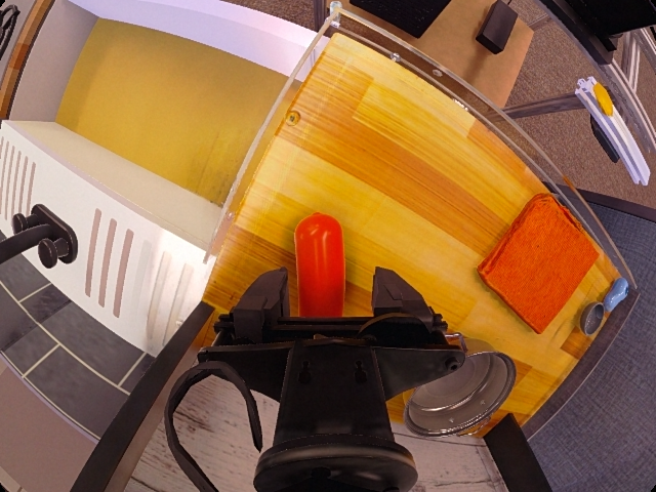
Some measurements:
> remaining gripper advance to the grey scoop @ x=595, y=310?
0.9 inches
> Which way and how far, on each of its three axes, should the hand travel to reach the spot at pixel x=289, y=218?
1.0 inches to the left; 1.4 inches up; 1.0 inches forward
> The spot at pixel x=376, y=252: nearer than 4 inches to the end effector's fingertips?
yes
> Please estimate how far the spot at pixel x=418, y=215 lies ahead of the gripper tips along its pointing axis.
1.0 inches
> alignment move for the grey scoop @ x=595, y=310?
10.9 inches to the right; 2.1 inches down
> What two moves in the plane perpendicular to the gripper's axis would put the TCP in line with the spot at pixel x=418, y=215?
2.2 inches to the right; 1.4 inches up
